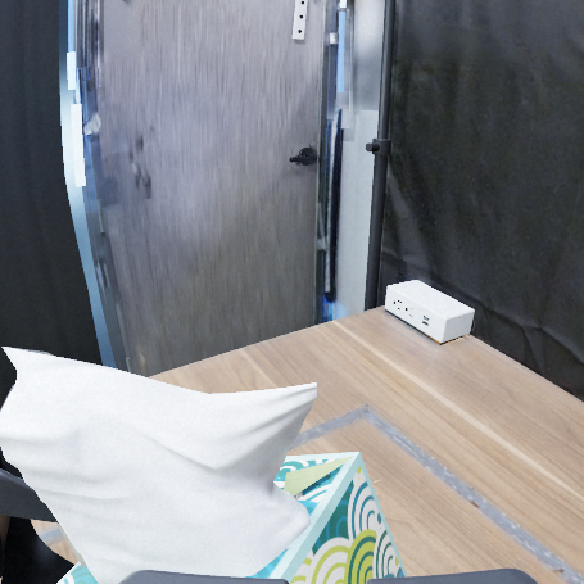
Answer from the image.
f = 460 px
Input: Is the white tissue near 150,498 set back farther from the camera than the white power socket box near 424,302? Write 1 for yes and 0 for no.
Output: 0
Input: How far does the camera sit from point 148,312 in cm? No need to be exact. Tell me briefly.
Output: Close to 184 cm.
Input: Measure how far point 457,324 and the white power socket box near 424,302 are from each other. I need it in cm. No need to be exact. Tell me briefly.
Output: Just about 6 cm.
